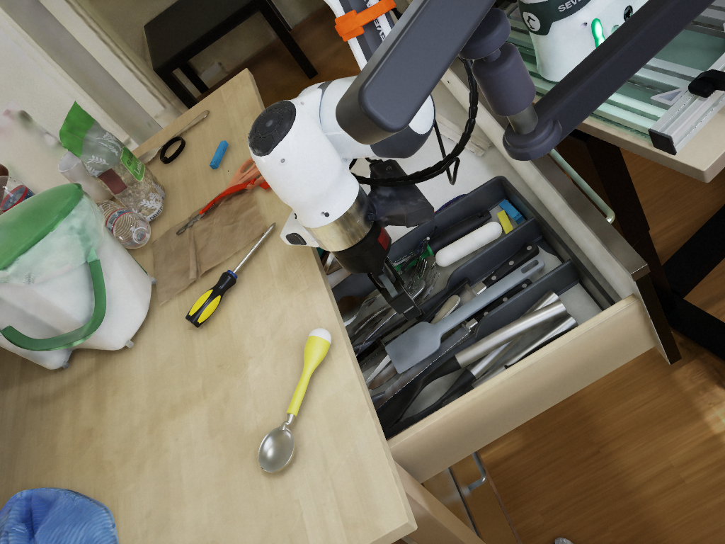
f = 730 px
**The kitchen utensil at column 507, row 333 is how far from the camera?
[a] 1.941 m
[b] 0.953 m
[c] 3.954 m**
b

**How far away from the viewer does the white bin at column 80, row 301 sit?
[a] 0.728 m
[b] 0.505 m
[c] 1.051 m**
c

**From this vantage point, how far off is the grey spatula at column 413, row 341?
[a] 1.668 m
[b] 1.045 m**
b

